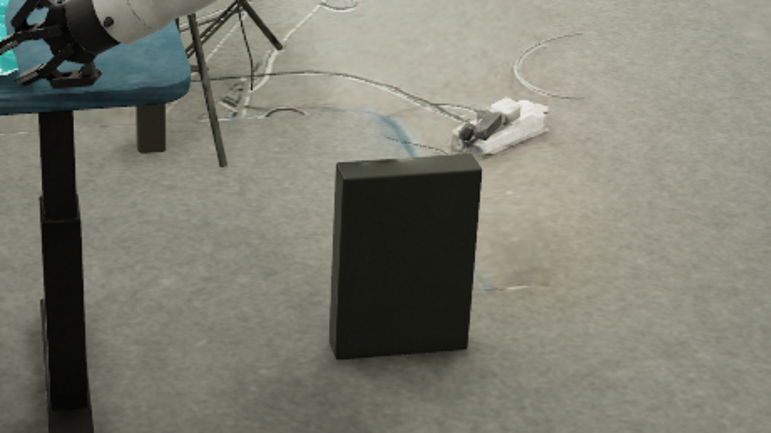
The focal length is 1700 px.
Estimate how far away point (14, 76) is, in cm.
212.8
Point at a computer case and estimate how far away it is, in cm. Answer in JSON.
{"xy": [387, 303], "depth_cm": 282.9}
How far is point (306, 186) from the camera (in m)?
3.393
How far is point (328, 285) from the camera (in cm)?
307.6
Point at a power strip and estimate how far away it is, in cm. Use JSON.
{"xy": [524, 126], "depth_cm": 355.6}
